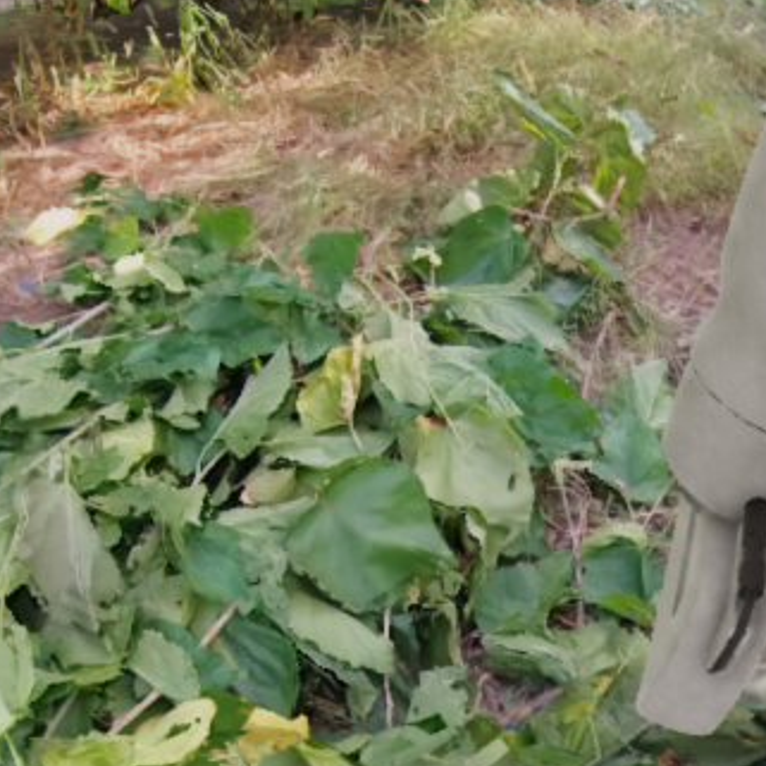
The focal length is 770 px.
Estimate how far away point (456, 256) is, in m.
1.232
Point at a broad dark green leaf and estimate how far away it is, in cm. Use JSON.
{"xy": [328, 545], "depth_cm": 67.0}
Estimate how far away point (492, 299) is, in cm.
105.9
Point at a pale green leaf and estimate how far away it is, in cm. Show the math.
Pixel: (447, 468)
Edges: (420, 446), (534, 486)
Size in the image = √((534 − 420)² + (486 − 446)²) = 121 px
Physical size ≈ 12.3 cm
Distance = focal length × physical size ÷ size in the image = 770 × 12.3 ÷ 121 = 78.3 cm
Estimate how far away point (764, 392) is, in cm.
25.4
